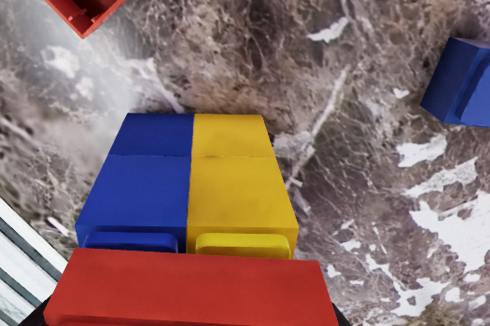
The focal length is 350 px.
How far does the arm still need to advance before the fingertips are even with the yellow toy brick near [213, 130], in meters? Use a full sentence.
The remaining forward travel before the fingers are even with the yellow toy brick near [213, 130] is 0.074 meters.
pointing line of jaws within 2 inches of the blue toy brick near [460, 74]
nope
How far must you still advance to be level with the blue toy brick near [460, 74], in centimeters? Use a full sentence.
The axial distance from the jaws to the blue toy brick near [460, 74] is 8.0 centimeters.
